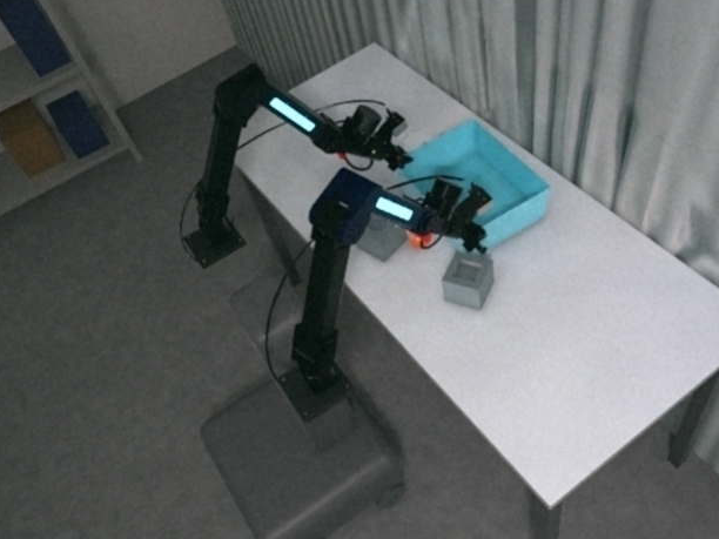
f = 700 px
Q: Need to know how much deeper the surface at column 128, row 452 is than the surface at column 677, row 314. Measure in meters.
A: 0.91
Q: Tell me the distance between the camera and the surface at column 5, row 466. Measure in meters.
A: 2.45
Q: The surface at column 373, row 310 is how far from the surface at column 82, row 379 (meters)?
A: 1.47
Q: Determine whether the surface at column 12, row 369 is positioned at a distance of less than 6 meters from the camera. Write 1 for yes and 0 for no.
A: 1
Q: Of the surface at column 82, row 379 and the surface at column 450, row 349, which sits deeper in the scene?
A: surface at column 82, row 379
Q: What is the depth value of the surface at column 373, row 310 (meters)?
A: 1.64
